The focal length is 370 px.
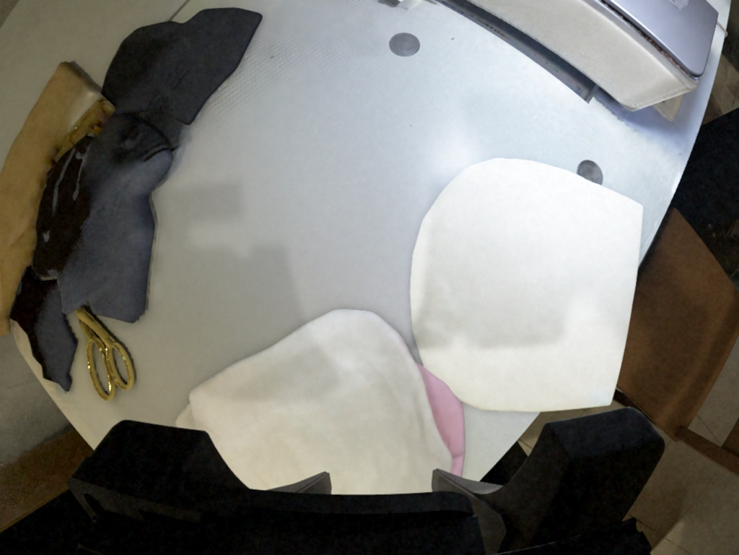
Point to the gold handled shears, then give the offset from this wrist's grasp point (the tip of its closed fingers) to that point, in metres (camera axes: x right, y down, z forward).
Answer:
(85, 327), offset (-0.278, -0.042, 0.131)

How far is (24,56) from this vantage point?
0.296 meters

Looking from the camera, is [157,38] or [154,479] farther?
[157,38]

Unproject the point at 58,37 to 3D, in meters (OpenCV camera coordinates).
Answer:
(-0.422, -0.325, 0.289)

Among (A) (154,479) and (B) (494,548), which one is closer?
(A) (154,479)

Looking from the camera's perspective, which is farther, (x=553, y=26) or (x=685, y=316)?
(x=685, y=316)

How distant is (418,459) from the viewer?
0.805 ft

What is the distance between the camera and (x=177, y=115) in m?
0.268

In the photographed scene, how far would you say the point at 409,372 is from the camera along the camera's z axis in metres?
0.253

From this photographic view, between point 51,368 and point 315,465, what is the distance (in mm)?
307

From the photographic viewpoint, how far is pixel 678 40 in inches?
5.49

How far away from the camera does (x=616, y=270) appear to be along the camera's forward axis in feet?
0.805

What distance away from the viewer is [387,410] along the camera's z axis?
0.812 feet

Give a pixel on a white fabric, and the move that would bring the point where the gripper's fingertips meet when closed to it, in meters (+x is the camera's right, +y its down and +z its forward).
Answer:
(566, 261), offset (0.143, -0.101, 0.103)

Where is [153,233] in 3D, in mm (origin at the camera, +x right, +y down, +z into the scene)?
(-183, -37, 272)

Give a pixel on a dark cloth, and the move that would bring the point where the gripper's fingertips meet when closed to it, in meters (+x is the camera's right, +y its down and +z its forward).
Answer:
[76,242], offset (-0.275, -0.121, 0.116)

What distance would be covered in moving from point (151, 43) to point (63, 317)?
11.49 inches

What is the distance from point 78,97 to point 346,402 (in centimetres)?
39.7

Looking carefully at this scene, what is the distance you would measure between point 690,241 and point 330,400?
0.721 meters

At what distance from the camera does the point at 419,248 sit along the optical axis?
0.848ft
